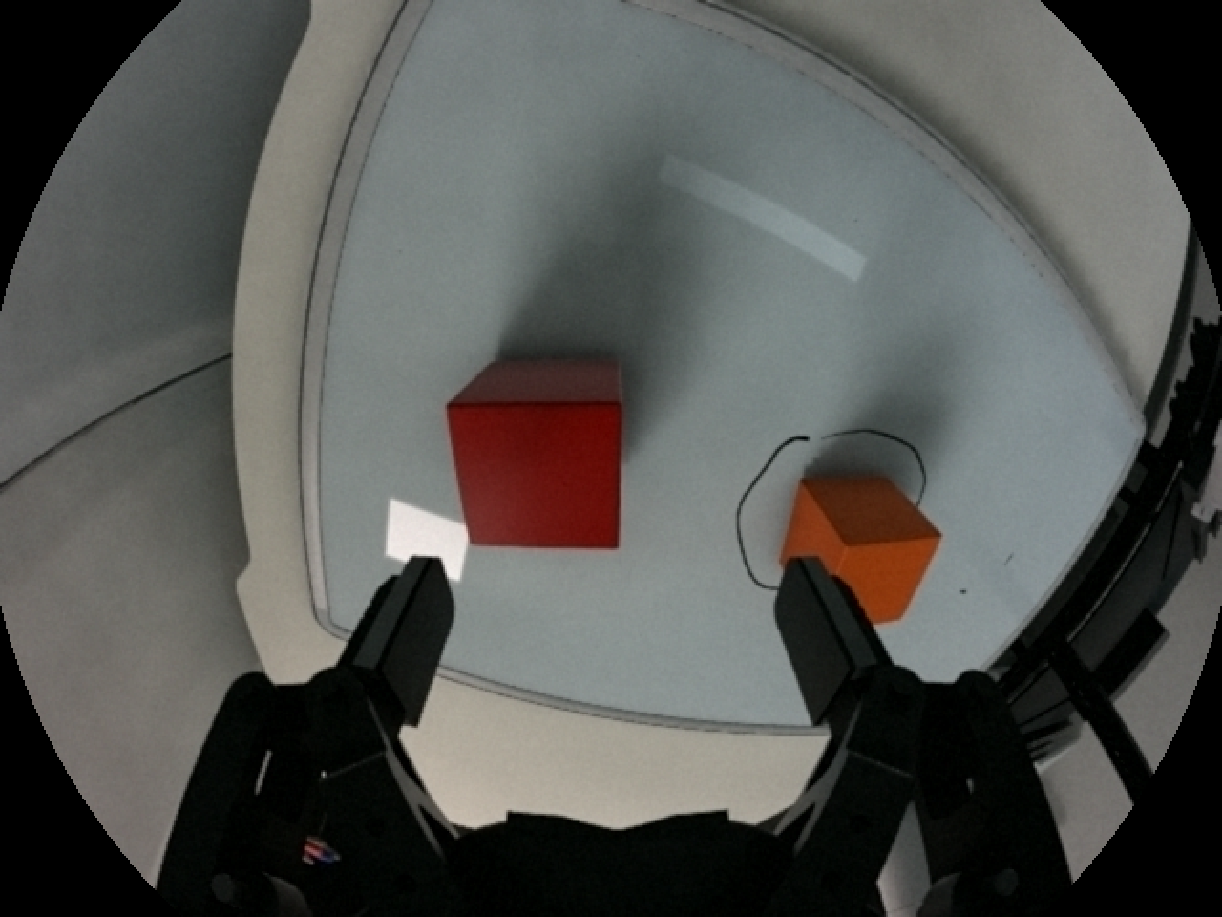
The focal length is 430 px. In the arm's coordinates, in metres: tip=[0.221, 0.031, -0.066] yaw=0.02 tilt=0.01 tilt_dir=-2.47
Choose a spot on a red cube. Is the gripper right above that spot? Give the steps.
Red cube: at (543, 478)
Where the gripper would land: (614, 517)
Gap right in the image ≈ -0.021 m
Gap up in the image ≈ 0.013 m
Image right, in the arm's axes = (cos(yaw), sin(yaw)) = (cos(0.02), sin(0.02)) = (1.000, 0.020)
Image up, in the arm's axes = (-sin(yaw), cos(yaw)) = (-0.020, 1.000)
Move = gap right * image right + gap up * image up = -0.021 * (1.000, 0.020) + 0.013 * (-0.020, 1.000) = (-0.021, 0.013) m
Goal = tip + move = (0.221, 0.031) + (-0.021, 0.013) = (0.200, 0.044) m
Distance to move = sqrt((-0.021)^2 + 0.013^2) = 0.025 m
Lined up (within 0.02 m)? 0.025 >= 0.02, so no
